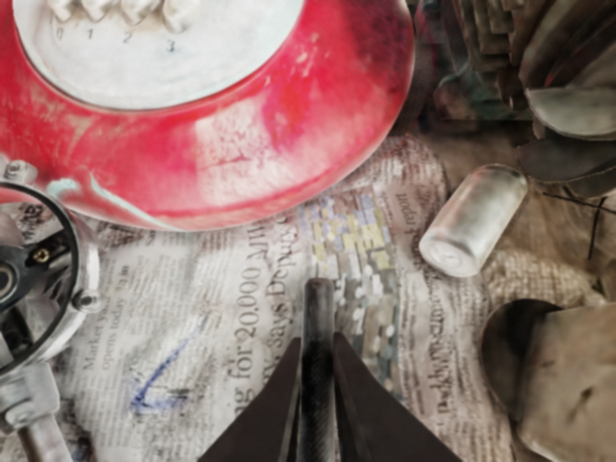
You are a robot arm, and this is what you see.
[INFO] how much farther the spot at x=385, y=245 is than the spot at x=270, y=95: 0.023m
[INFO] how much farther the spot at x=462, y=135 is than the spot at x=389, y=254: 0.030m
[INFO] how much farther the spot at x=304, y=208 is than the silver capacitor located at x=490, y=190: 0.026m
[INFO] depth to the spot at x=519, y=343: 0.128m
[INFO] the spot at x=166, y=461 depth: 0.114m
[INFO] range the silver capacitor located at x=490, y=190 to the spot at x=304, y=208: 0.086m
